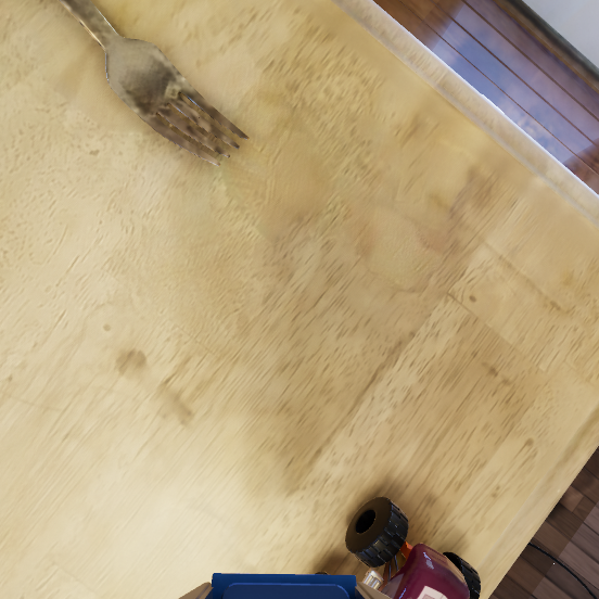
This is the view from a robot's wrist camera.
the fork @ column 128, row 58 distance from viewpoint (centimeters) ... 20.1
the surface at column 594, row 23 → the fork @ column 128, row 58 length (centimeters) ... 138.5
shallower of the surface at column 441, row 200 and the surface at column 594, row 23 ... surface at column 441, row 200
